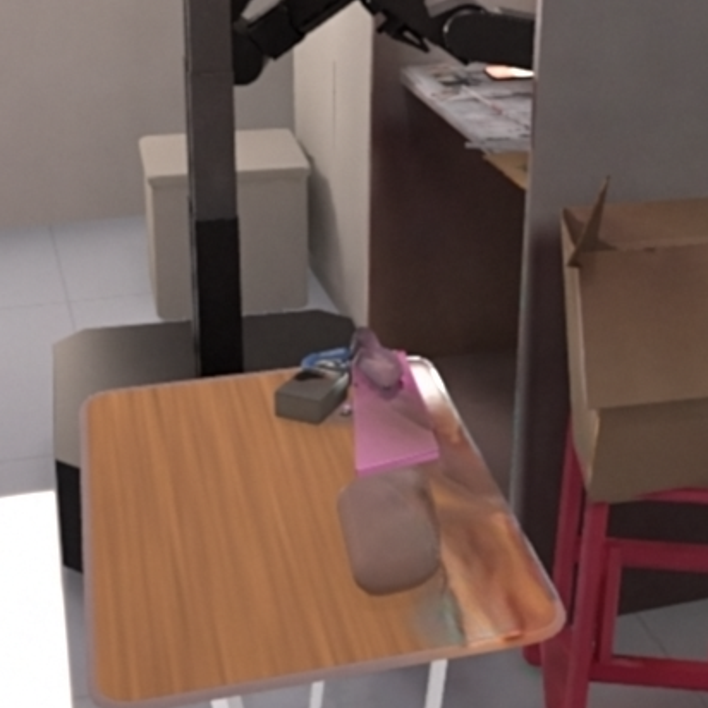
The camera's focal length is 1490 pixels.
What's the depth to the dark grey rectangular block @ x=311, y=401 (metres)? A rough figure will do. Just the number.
2.1
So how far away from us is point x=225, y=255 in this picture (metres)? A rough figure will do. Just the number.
2.7
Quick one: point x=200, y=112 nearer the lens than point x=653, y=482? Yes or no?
No
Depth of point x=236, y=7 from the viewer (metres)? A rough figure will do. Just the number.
2.8
